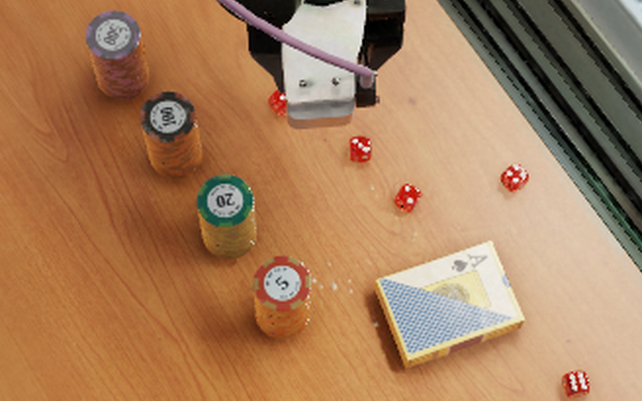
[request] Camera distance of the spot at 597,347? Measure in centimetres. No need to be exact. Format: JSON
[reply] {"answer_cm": 107}
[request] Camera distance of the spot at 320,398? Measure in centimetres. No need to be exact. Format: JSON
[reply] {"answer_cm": 106}
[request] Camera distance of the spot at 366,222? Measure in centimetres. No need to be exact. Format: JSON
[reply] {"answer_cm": 110}
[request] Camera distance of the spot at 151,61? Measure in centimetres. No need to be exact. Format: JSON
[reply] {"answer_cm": 115}
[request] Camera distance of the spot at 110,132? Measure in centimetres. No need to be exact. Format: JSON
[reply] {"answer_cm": 113}
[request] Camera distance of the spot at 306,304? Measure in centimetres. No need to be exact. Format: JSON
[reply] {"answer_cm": 102}
